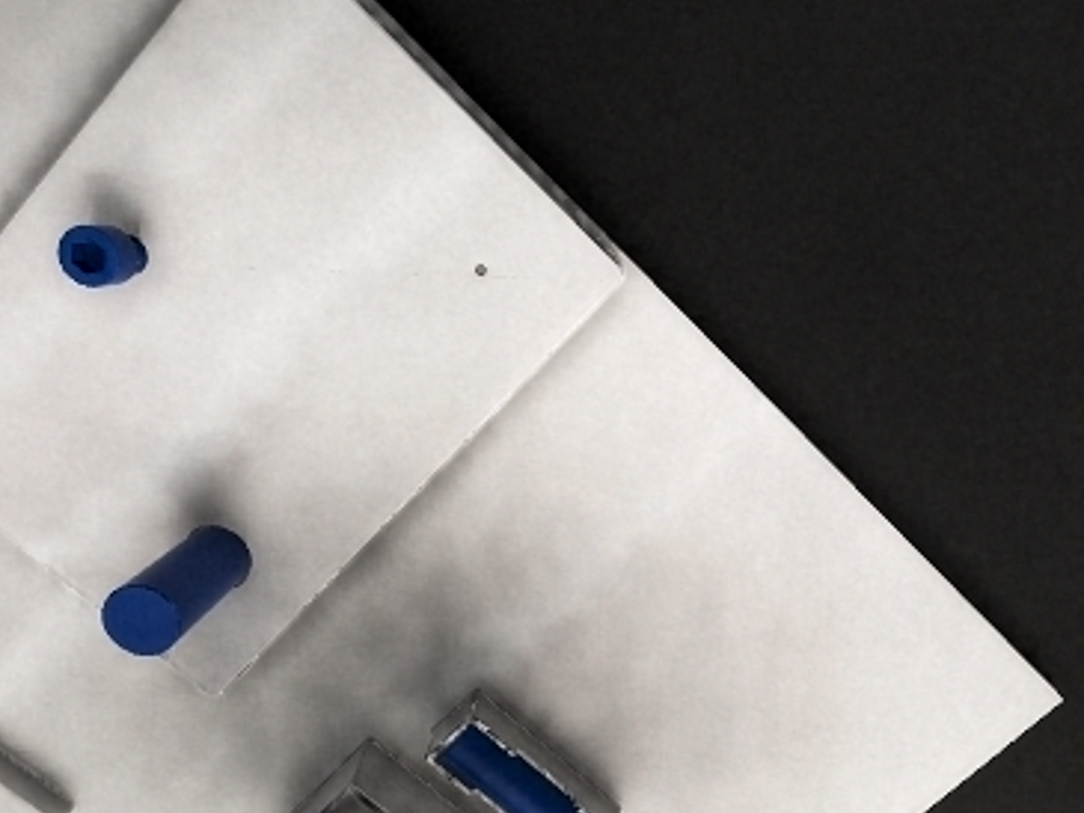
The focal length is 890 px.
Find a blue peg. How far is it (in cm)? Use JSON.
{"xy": [164, 597], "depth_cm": 18.1}
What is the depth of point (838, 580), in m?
0.23
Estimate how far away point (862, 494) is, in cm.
23.5
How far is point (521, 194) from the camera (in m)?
0.20
